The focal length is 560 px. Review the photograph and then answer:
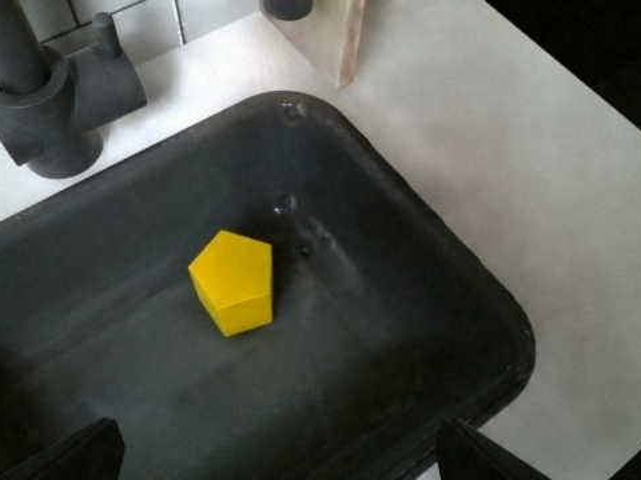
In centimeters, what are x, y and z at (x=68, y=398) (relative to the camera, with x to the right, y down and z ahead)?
(-12.1, 7.6, 26.3)

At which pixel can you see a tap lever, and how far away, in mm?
(108, 58), 230 mm

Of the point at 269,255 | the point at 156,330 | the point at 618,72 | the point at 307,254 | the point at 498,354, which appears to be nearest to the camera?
the point at 498,354

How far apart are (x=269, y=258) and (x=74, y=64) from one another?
0.384ft

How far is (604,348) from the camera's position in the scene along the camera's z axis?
227mm

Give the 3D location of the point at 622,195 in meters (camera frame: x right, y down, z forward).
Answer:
(0.138, -0.020, 0.263)

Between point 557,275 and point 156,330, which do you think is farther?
point 156,330

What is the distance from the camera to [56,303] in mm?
270

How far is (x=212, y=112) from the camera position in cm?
27.3

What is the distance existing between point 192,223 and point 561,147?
18.7 centimetres

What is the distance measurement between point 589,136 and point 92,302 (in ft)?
0.853

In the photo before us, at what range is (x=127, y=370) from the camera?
27.1 centimetres

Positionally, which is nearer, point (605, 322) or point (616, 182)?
point (605, 322)

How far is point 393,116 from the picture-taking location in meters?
0.278

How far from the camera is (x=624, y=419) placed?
0.215 m

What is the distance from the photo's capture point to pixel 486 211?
255 mm

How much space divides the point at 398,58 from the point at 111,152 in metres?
0.154

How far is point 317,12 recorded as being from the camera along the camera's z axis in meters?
0.260

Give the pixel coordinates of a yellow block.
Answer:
[222,278]
